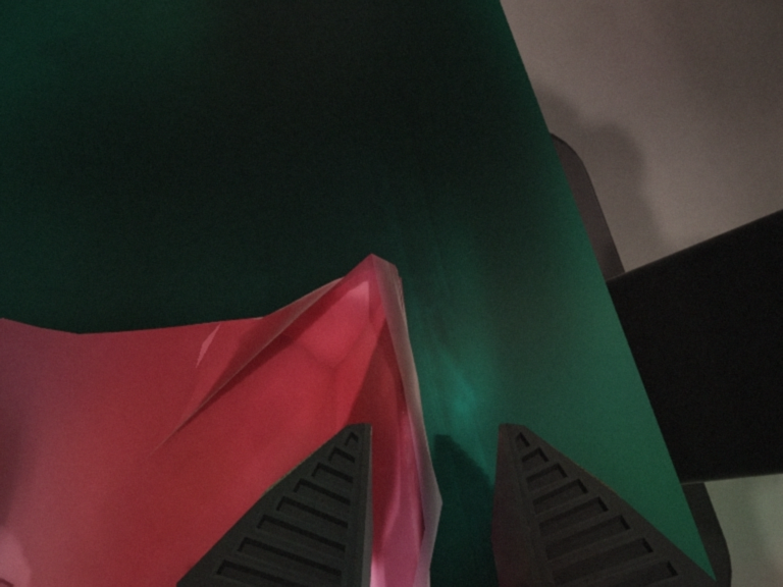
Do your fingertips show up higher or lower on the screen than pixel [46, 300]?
In the photo, the fingertips appear lower than pixel [46, 300].
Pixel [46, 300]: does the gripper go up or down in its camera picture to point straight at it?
The answer is up.
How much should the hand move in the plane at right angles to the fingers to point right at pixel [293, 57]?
It needs 37 mm to the left and 53 mm up.
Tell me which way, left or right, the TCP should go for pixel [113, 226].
left
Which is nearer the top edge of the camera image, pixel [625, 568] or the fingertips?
The fingertips are nearer the top of the camera image than pixel [625, 568].
